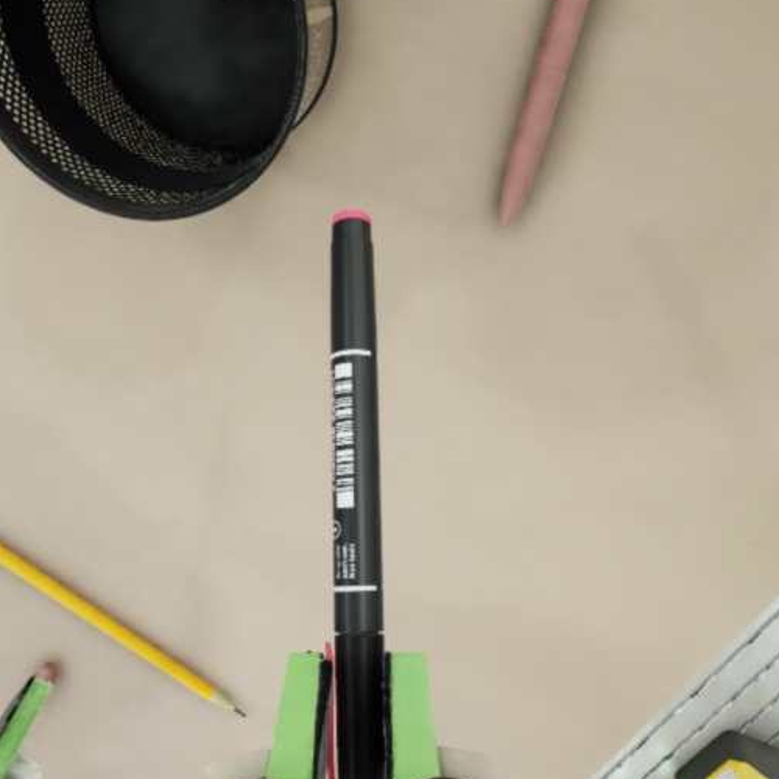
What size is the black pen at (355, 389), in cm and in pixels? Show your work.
Real size ≈ 9.4 cm
Endpoints: (353, 209), (359, 635)
Size in pixels = √((359 - 353)² + (635 - 209)²) = 426 px
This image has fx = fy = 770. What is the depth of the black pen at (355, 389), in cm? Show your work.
Distance = focal length × real size / size in pixels = 770 × 9.4 / 426 = 17.0 cm
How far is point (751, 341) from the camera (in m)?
0.311
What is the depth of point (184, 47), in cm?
25.9
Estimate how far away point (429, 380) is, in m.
0.325
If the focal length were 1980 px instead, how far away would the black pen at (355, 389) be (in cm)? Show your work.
Distance = focal length × real size / size in pixels = 1980 × 9.4 / 426 = 43.7 cm
